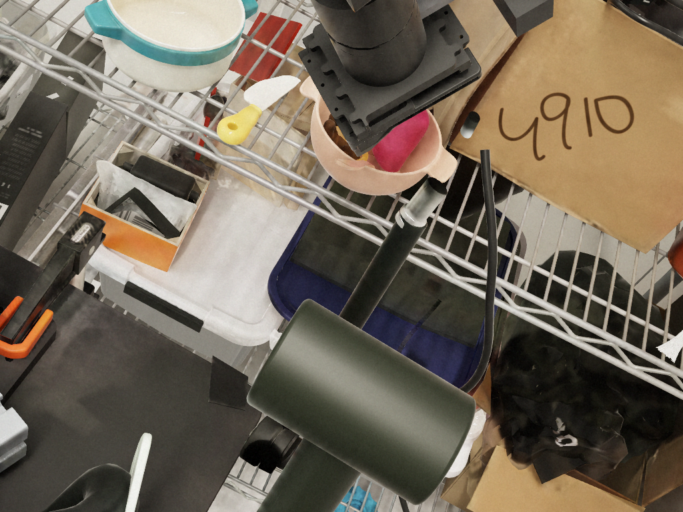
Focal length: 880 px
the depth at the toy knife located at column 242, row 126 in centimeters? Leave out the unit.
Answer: 77.8
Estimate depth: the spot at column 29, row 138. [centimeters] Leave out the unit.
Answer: 130.8
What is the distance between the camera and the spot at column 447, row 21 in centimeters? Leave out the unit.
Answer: 56.9
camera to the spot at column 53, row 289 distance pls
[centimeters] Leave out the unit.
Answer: 57.0
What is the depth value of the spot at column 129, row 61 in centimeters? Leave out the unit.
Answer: 77.1
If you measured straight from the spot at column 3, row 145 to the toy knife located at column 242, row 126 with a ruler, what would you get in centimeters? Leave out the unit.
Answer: 65.3
